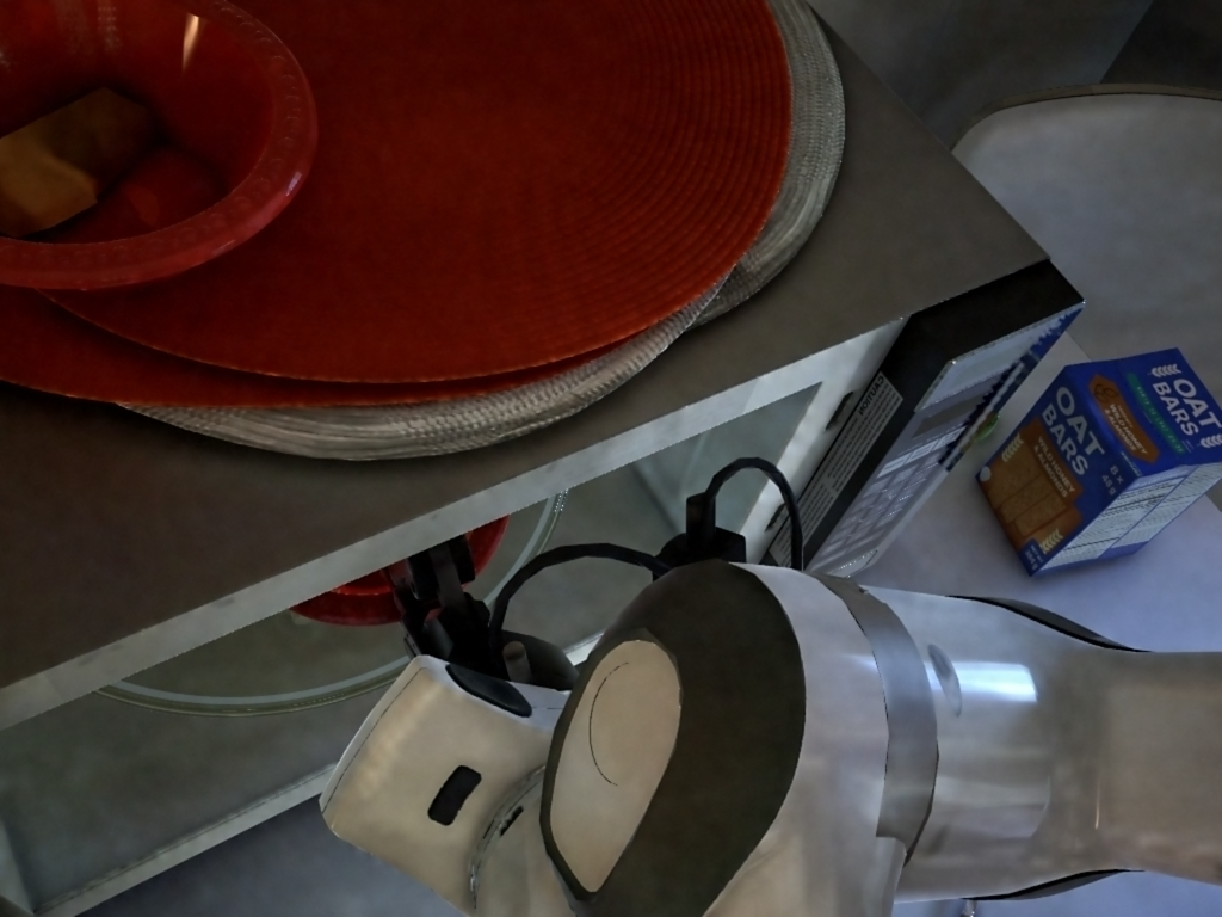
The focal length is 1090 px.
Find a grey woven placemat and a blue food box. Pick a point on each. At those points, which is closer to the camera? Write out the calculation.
Grey woven placemat: at (504, 423), depth ~ 40.1 cm
Blue food box: at (1066, 498), depth ~ 72.8 cm
Comparison: 40.1 < 72.8
Closer to the camera: grey woven placemat
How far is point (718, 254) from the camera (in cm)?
45.3
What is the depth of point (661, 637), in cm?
28.6
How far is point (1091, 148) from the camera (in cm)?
105.0
